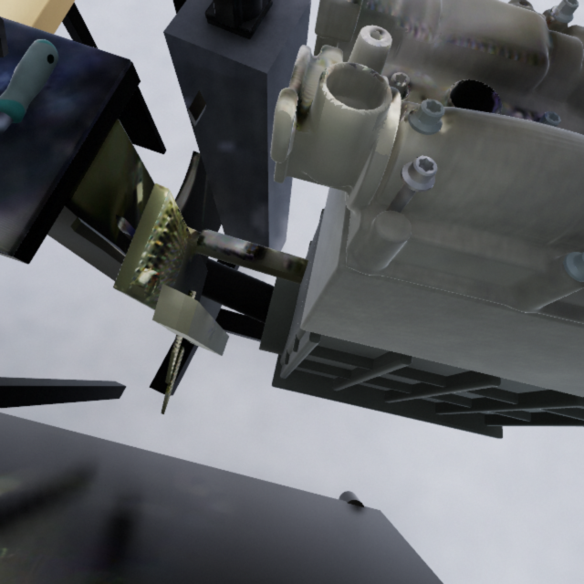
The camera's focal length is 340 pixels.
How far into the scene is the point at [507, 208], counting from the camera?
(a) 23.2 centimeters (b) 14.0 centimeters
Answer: (b) 14.0 centimeters
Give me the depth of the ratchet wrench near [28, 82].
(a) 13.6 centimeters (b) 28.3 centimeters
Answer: (b) 28.3 centimeters
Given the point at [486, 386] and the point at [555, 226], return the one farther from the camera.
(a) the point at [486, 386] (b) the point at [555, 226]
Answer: (a) the point at [486, 386]
